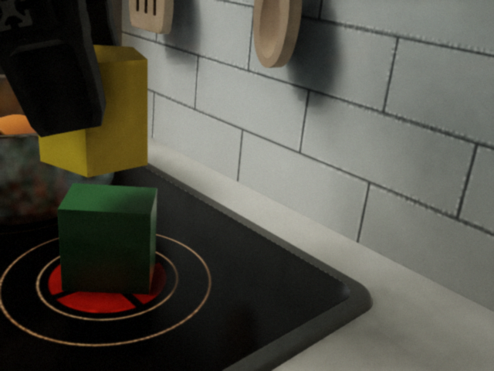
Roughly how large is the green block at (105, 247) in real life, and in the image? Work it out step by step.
Physical size ≈ 4.6 cm
Edge pixels: (103, 292), (108, 185)
Apparent size = √((108 − 103)² + (292 − 185)²) = 107 px
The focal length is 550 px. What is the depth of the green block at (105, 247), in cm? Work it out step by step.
Depth = focal length × physical size ÷ apparent size = 550 × 4.6 ÷ 107 = 23.6 cm
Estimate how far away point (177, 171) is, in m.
0.375
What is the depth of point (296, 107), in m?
0.315
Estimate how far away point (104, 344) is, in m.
0.205
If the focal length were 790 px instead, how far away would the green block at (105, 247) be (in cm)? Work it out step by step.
Depth = focal length × physical size ÷ apparent size = 790 × 4.6 ÷ 107 = 34.0 cm
